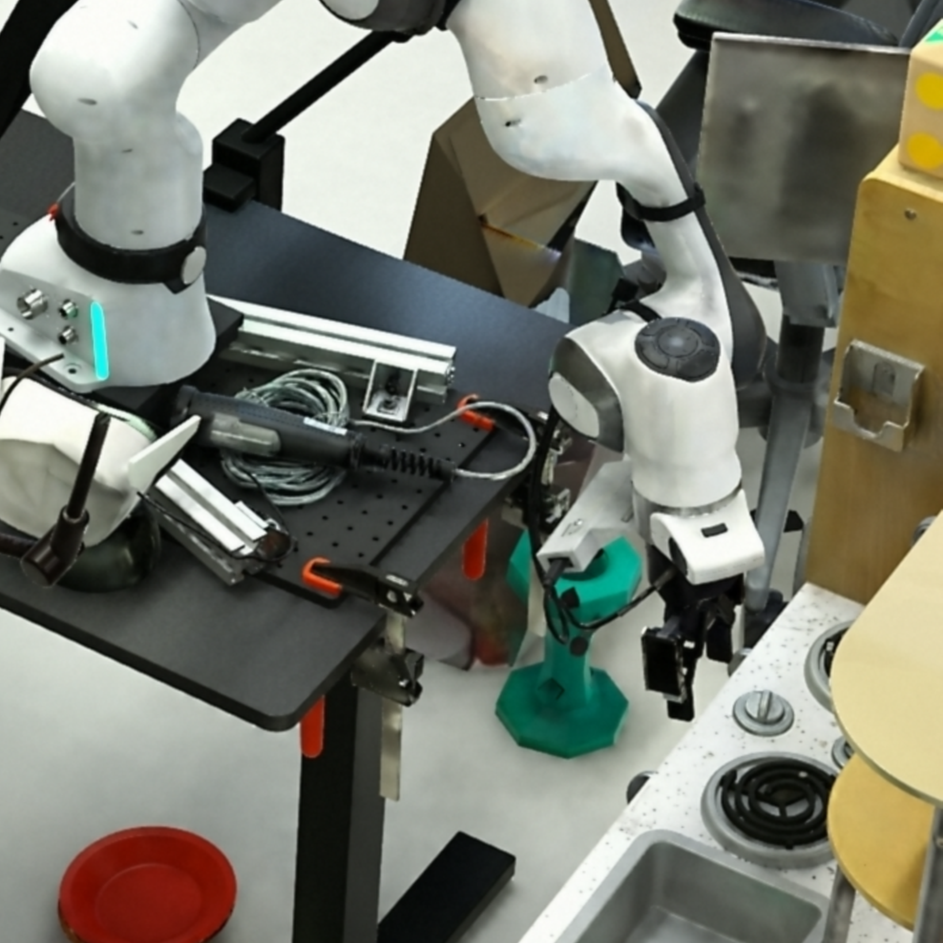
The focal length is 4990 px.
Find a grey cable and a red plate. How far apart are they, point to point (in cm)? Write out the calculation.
Grey cable: at (279, 389), depth ≈ 442.0 cm
Red plate: at (122, 889), depth ≈ 494.0 cm
Offset across the image ≈ 51.6 cm
Depth offset = 494.0 - 442.0 = 52.0 cm
Distance = sqrt(offset across the image^2 + depth offset^2) = sqrt(51.6^2 + 52.0^2) = 73.3 cm
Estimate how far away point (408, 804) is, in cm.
507.2
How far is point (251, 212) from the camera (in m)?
4.675
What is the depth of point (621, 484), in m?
4.062
